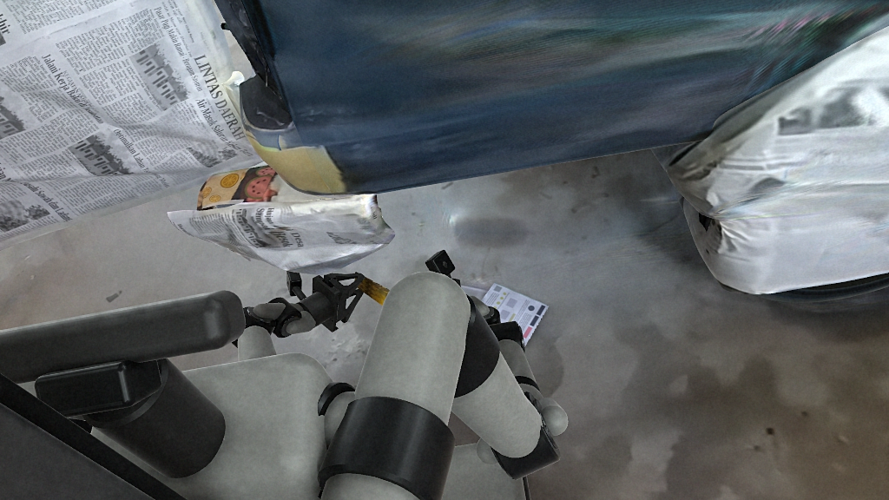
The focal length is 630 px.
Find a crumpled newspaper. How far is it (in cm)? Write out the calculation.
Position in the image: (349, 231)
Endpoints: (198, 197), (385, 246)
Apparent size = √((385 − 198)² + (246 − 197)²) = 193 px
Actual size ≈ 27.6 cm
Distance from the camera = focal length × actual size / apparent size = 630 × 27.6 / 193 = 90.1 cm
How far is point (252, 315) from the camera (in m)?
1.047
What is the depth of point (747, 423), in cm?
114.5
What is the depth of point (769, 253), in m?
1.054
